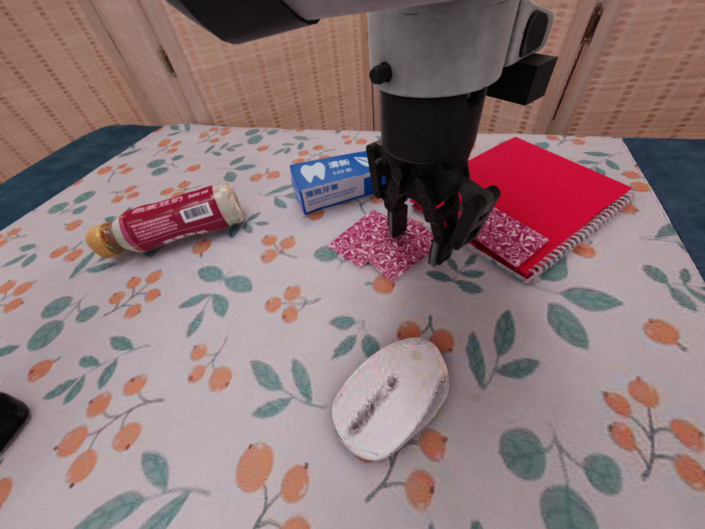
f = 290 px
range to the white computer mouse at <401, 409> = 0.201 metres.
the red spiral notebook at <523, 169> camera distance = 0.388 metres.
the surface at <386, 254> depth estimate = 0.331 metres.
front-most of the playing card at <380, 252>, the surface at <330, 10> = The surface at <330, 10>.
